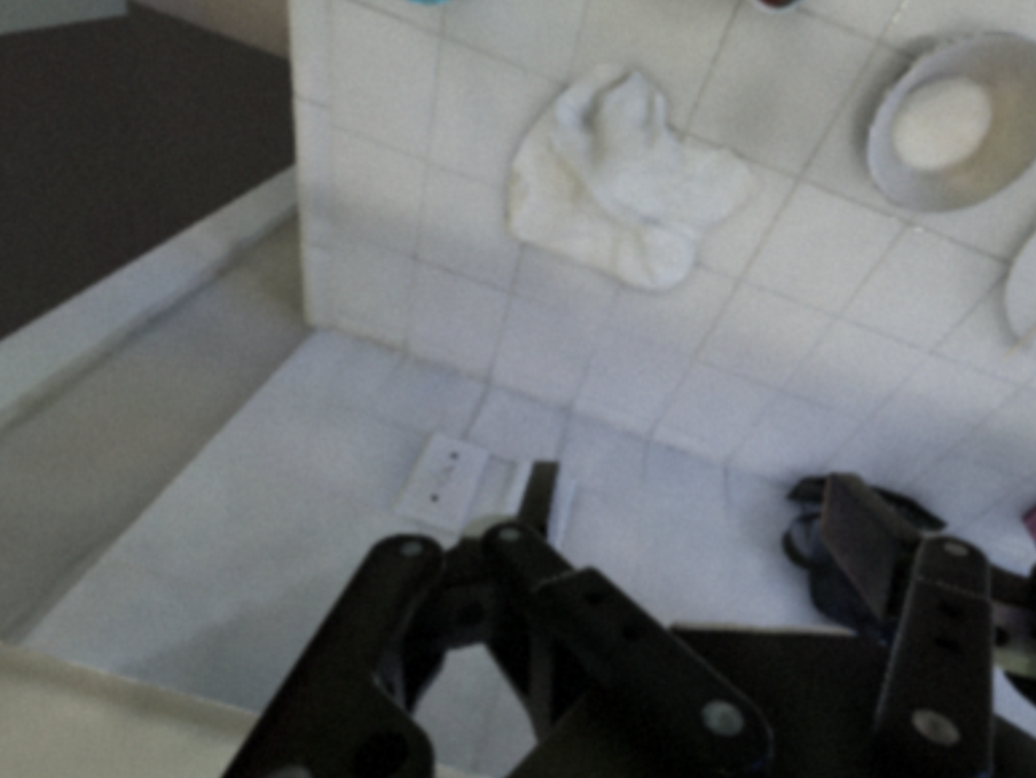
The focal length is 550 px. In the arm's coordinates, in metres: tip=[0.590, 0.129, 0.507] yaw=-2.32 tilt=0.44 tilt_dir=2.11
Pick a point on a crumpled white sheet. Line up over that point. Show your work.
Crumpled white sheet: pixel (615, 197)
Going straight down, the gripper lands at: (695, 118)
Offset right in the image ≈ -0.063 m
Offset up in the image ≈ -0.066 m
Image right, in the arm's axes = (cos(yaw), sin(yaw)) = (cos(-2.32), sin(-2.32)) = (-0.681, -0.732)
Image up, in the arm's axes = (-sin(yaw), cos(yaw)) = (0.732, -0.681)
Move = offset right × image right + offset up × image up = -0.063 × (-0.681, -0.732) + (-0.066) × (0.732, -0.681) = (-0.005, 0.091) m
Target = tip + move = (0.590, 0.129) + (-0.005, 0.091) = (0.585, 0.220) m
Distance to move = √((-0.005)² + 0.091²) = 0.091 m
Lined up before the move (within 0.02 m)? 0.091 ≥ 0.02, so no
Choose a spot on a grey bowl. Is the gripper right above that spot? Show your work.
Grey bowl: pixel (1002, 60)
Going straight down, the gripper lands at: (695, 118)
Offset right in the image ≈ 0.212 m
Offset up in the image ≈ 0.060 m
Image right, in the arm's axes = (cos(yaw), sin(yaw)) = (cos(-2.32), sin(-2.32)) = (-0.681, -0.732)
Image up, in the arm's axes = (-sin(yaw), cos(yaw)) = (0.732, -0.681)
Move = offset right × image right + offset up × image up = 0.212 × (-0.681, -0.732) + 0.060 × (0.732, -0.681) = (-0.100, -0.196) m
Target = tip + move = (0.590, 0.129) + (-0.100, -0.196) = (0.490, -0.067) m
Distance to move = √((-0.100)² + (-0.196)²) = 0.220 m
Lined up (within 0.02 m)? 0.220 ≥ 0.02, so no
